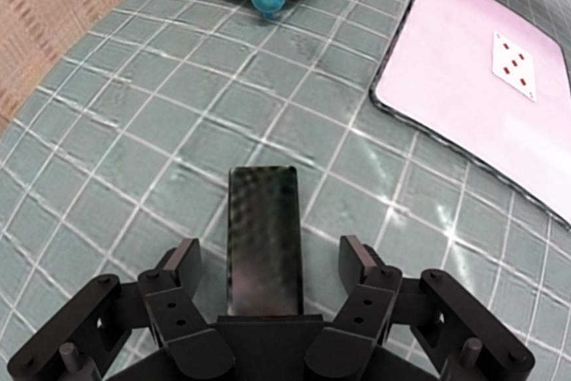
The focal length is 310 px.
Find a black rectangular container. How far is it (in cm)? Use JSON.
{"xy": [259, 255], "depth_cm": 14.1}
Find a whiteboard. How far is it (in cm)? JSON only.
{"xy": [451, 78], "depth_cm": 22.0}
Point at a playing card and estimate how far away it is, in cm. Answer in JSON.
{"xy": [505, 55], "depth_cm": 23.5}
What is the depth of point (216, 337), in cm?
6.5
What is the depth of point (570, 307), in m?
0.150
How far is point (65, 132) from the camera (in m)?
0.213
